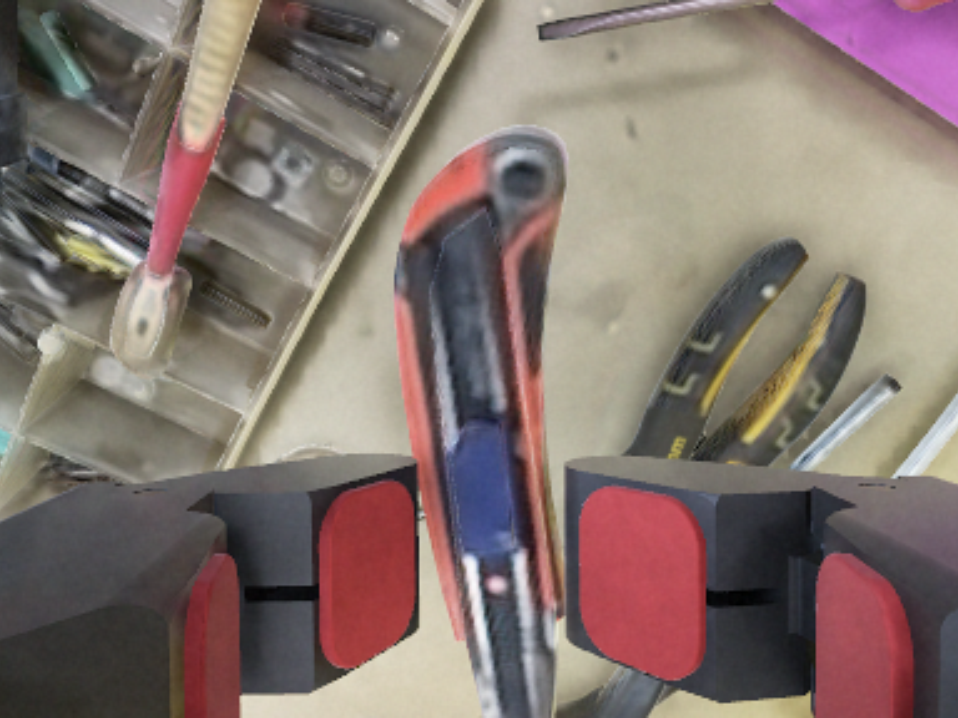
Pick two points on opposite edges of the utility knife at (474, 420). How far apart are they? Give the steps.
True size ≈ 3.1 cm
Edges: (406, 420), (545, 421)
Size in pixels = √((545 - 406)² + (421 - 420)²) = 139 px
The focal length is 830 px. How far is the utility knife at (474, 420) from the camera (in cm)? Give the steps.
Depth = focal length · true size / size in pixels = 830 · 3.1 / 139 = 18.5 cm
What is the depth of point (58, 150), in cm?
21.7
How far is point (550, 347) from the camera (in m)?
0.29
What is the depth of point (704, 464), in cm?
18.0
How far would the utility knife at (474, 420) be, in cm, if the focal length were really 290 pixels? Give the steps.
Depth = focal length · true size / size in pixels = 290 · 3.1 / 139 = 6.5 cm
